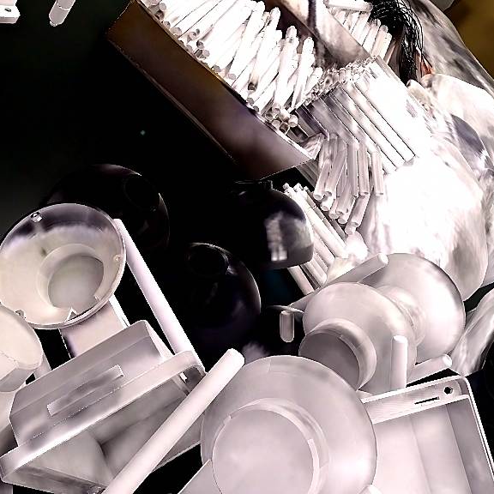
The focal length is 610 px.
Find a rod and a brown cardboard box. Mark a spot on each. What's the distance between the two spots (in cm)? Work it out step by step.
Rod: pixel (272, 27), depth: about 68.1 cm
Brown cardboard box: pixel (185, 93), depth: about 62.1 cm
Difference in the image plane: about 12.7 cm
Depth difference = 68.1 - 62.1 = 6.0 cm
Straight-line distance = sqrt(difference in the image plane^2 + depth difference^2) = sqrt(12.7^2 + 6.0^2) = 14.0 cm
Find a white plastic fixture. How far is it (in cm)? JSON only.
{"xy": [302, 429], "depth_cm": 25.5}
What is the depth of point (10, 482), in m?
0.267
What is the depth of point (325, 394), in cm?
28.1
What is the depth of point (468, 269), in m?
0.669
